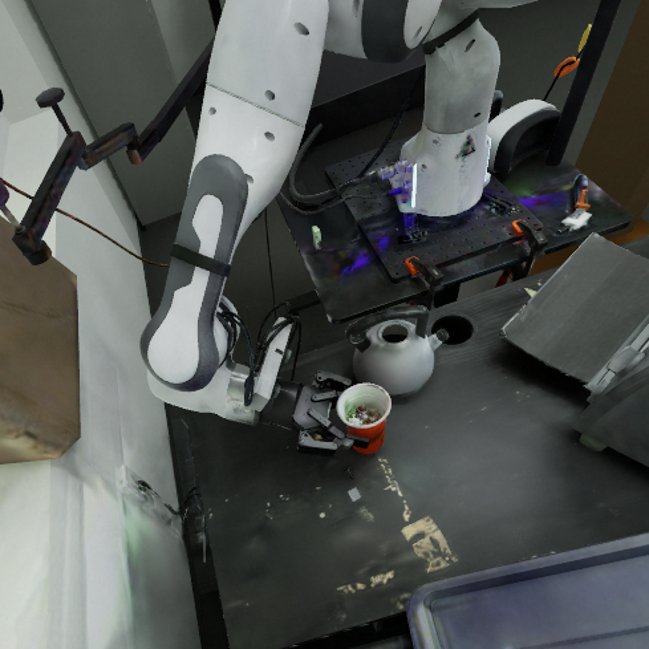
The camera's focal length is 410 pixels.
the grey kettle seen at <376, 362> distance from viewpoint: 70.6 cm
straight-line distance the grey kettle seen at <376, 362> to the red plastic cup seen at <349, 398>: 9.6 cm
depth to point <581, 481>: 59.7 cm
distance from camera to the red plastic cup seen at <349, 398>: 63.3 cm
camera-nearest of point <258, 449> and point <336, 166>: point <258, 449>
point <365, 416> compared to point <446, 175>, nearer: point <365, 416>
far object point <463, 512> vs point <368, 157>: point <368, 157>
